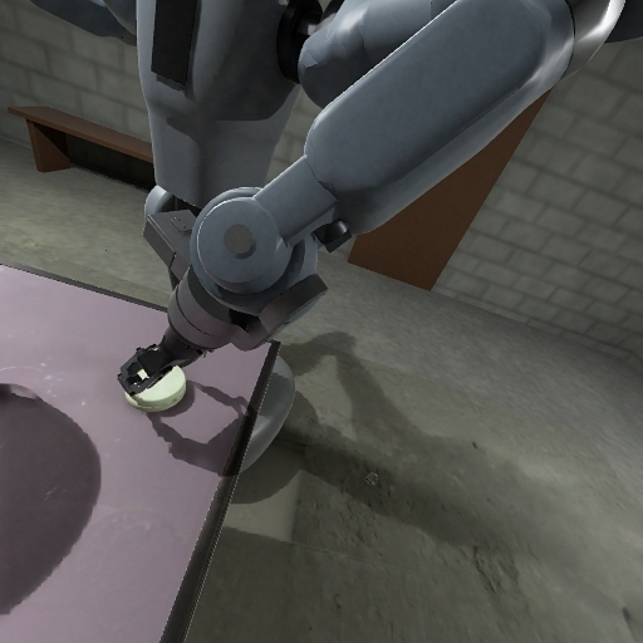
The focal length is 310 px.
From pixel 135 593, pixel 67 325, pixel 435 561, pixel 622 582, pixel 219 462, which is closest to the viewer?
pixel 135 593

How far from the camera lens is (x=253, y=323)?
0.270 metres

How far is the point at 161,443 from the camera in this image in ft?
1.301

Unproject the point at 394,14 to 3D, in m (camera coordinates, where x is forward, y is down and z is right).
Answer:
(0.338, -0.331, 0.079)

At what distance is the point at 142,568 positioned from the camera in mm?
302

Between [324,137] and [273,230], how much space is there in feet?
0.211

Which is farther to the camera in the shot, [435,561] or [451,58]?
[435,561]

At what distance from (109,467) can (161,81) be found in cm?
55.1

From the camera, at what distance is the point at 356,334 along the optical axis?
2121 millimetres

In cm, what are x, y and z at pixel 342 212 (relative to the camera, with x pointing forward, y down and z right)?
(21.2, -7.4, 1.4)

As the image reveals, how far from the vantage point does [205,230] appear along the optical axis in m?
0.202

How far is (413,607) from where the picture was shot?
0.986 metres

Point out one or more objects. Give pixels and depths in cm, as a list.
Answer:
- pale dough round [152,407]: 42.0 cm

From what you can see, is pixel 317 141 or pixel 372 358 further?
pixel 372 358

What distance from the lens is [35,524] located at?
304mm

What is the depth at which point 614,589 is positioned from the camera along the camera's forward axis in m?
1.242

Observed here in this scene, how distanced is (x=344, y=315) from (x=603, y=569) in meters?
1.756

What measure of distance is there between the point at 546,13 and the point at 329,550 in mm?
1275
